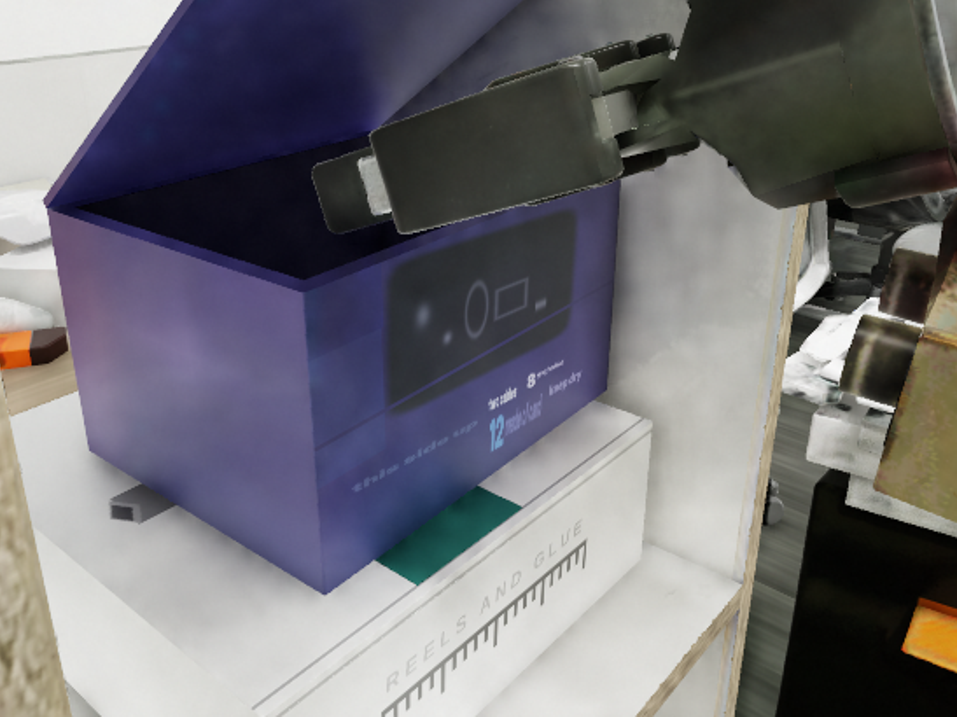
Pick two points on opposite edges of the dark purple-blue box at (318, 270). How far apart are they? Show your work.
True size ≈ 21.8 cm
Edges: (64, 317), (618, 215)
Apparent size = √((618 − 64)² + (317 − 215)²) = 563 px
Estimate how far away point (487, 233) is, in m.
0.308
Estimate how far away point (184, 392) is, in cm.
30.4
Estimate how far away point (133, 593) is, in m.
0.288
